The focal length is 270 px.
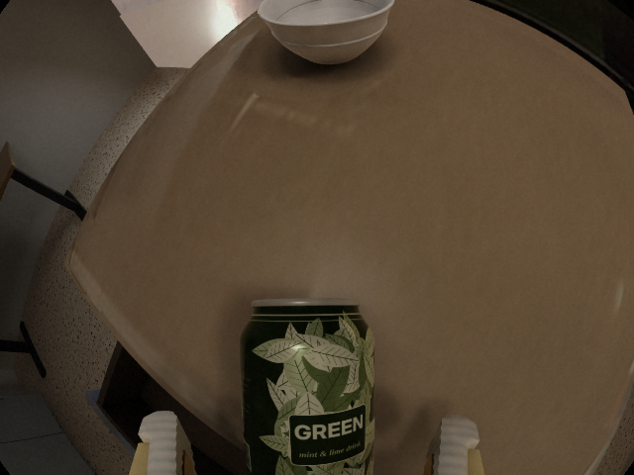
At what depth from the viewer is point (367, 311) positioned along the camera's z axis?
157 millimetres

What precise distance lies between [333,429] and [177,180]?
0.711 ft

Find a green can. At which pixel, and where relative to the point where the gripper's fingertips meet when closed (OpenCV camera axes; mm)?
(305,426), offset (0, -16, -20)

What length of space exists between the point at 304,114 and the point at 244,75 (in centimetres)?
9.8

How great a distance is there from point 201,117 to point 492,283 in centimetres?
28.5

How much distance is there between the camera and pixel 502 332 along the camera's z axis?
0.14 meters

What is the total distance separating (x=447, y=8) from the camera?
244 mm

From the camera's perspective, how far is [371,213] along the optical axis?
175 millimetres

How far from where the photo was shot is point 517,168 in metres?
0.17

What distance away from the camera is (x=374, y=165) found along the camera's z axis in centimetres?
18.5

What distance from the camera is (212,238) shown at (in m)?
0.19

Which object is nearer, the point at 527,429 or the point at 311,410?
the point at 311,410

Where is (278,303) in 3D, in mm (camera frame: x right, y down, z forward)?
(-16, 27, 107)

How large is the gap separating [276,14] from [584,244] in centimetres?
35.2

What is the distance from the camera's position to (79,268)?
0.20 metres

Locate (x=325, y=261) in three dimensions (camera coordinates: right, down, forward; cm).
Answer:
(0.5, 1.5, 17.0)

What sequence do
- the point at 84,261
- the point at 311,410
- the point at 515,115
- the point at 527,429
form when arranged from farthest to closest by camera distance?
the point at 84,261
the point at 515,115
the point at 527,429
the point at 311,410

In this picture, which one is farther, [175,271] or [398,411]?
[175,271]
